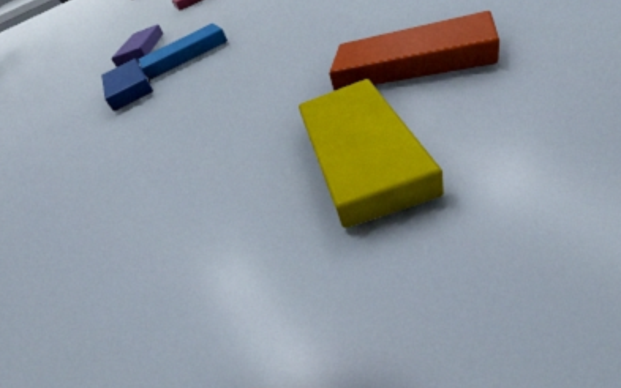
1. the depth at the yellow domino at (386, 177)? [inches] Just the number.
2.7
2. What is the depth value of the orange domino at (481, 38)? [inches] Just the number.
3.8
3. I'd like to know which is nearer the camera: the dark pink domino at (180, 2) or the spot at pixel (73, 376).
spot at pixel (73, 376)
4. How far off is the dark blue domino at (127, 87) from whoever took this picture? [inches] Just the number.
6.1
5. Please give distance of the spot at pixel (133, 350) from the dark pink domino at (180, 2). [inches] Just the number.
11.2
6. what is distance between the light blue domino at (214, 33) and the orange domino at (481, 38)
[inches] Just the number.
5.0
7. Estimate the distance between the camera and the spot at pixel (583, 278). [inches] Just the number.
2.1
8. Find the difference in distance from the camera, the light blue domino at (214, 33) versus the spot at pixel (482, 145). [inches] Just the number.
3.9
